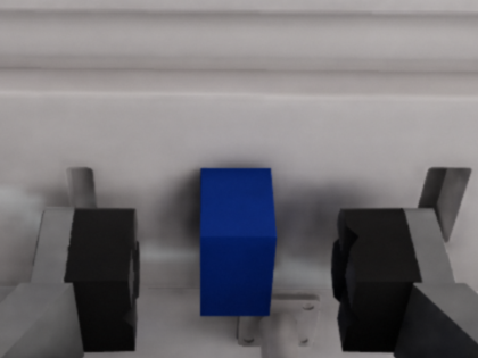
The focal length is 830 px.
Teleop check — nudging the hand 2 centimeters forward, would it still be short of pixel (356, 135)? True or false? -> false
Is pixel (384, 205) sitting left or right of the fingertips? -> right
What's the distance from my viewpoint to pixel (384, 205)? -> 14.9 centimeters
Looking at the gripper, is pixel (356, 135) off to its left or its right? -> right
